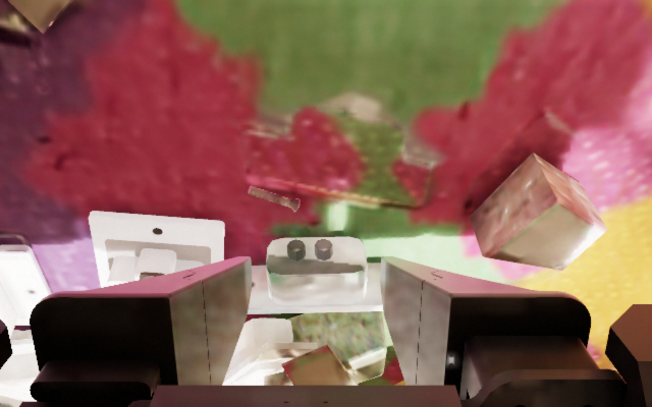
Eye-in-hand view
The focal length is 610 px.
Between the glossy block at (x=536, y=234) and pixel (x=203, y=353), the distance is 10 cm.
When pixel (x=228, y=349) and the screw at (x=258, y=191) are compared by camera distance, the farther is the screw at (x=258, y=191).
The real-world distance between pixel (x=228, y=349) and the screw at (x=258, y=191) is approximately 5 cm.
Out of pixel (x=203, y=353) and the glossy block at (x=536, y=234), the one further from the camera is the glossy block at (x=536, y=234).
